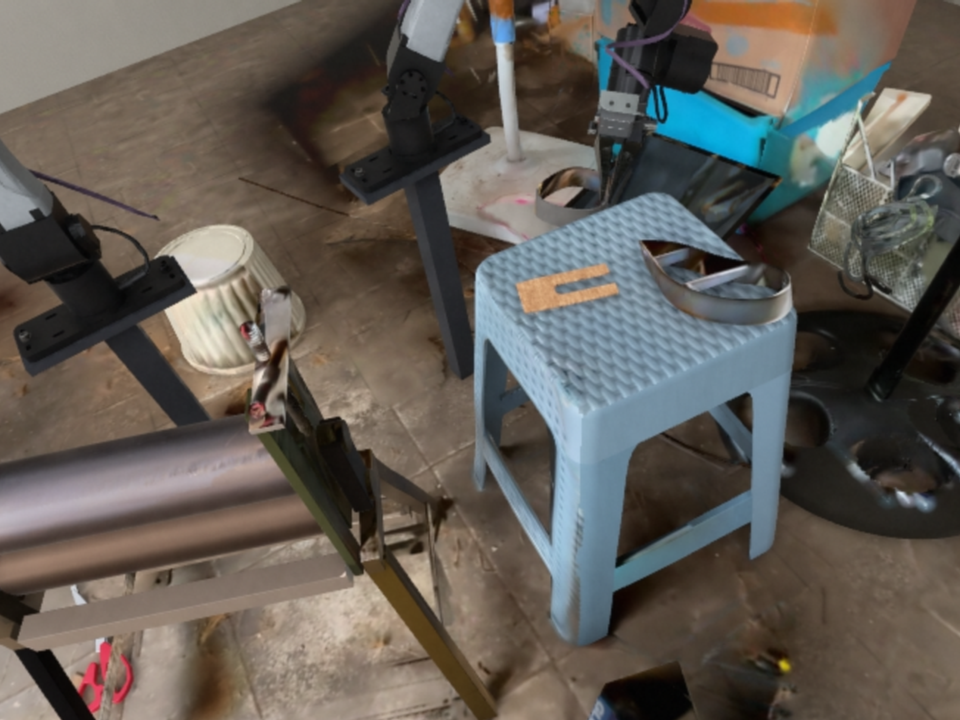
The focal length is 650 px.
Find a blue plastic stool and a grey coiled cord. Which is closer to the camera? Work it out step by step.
Blue plastic stool: at (672, 368), depth ≈ 64.2 cm
Grey coiled cord: at (881, 234), depth ≈ 105.2 cm
Depths: 64.2 < 105.2
Answer: blue plastic stool
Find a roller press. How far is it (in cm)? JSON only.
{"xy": [133, 511], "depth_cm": 60.0}
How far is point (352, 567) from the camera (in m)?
0.711
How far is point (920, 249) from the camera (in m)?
1.192
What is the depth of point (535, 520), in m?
0.889
